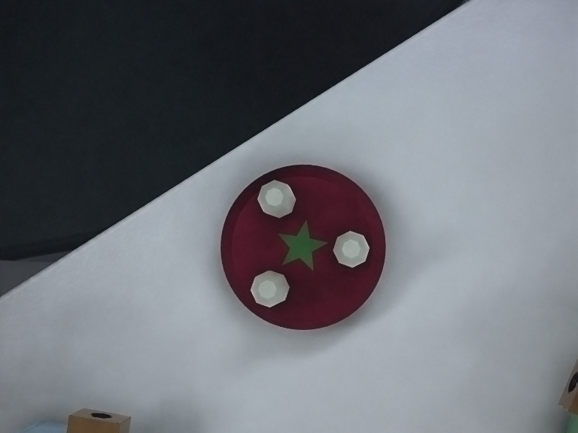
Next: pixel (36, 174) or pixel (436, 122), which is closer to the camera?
pixel (436, 122)
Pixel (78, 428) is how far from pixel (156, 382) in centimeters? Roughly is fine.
6 centimetres
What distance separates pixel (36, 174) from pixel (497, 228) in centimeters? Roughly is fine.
62 centimetres
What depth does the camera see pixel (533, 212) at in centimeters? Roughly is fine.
39 centimetres
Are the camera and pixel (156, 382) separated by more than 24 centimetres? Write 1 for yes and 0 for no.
1
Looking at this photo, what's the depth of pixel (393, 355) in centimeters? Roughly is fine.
39 centimetres
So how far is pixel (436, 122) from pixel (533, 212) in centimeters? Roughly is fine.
6 centimetres
